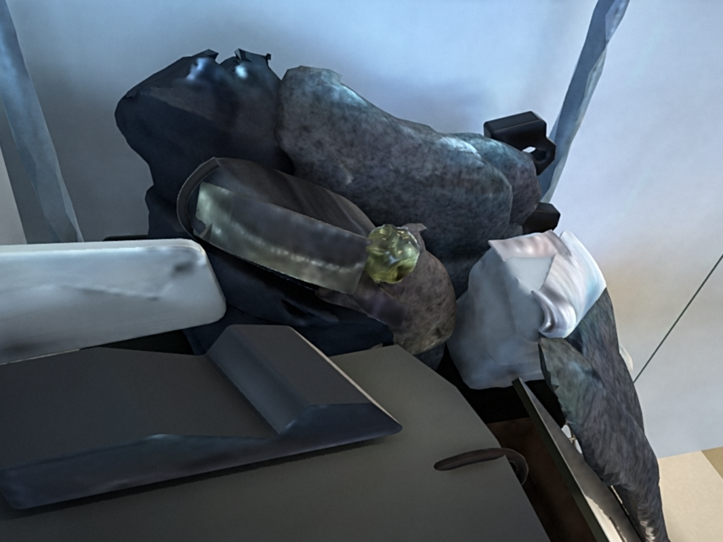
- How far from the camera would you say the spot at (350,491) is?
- 24.6 cm
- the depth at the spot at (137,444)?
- 21.7 cm
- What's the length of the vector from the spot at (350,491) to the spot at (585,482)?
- 17.5 cm
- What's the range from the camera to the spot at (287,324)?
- 30.6 cm
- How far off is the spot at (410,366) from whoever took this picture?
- 30.7 cm
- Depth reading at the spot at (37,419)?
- 22.1 cm
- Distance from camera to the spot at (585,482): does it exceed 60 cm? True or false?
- false
